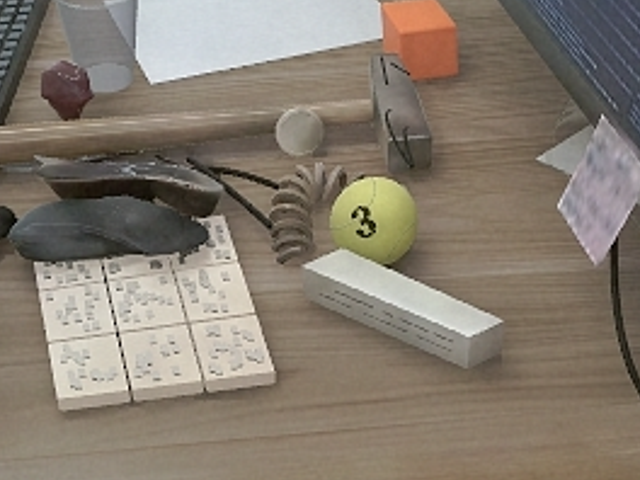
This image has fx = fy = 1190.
Query: Depth estimate for the grey coil @ (301, 180), please. Round it. Spell it out.
Result: Ninety-six centimetres.
Query: what is distance between the beige tiled square @ (78, 304) and the grey coil @ (301, 180)
Round it. Spell it out.
Result: Twenty-one centimetres.
Query: depth of the white long block @ (376, 284)
Round it. Spell it out.
Result: Eighty-four centimetres.
Query: depth of the plum @ (59, 83)
Round it. Spell it out.
Result: One hundred five centimetres.
Query: Say the depth of the spot at pixel (408, 95). Round it. Spell it out.
Result: One hundred five centimetres.
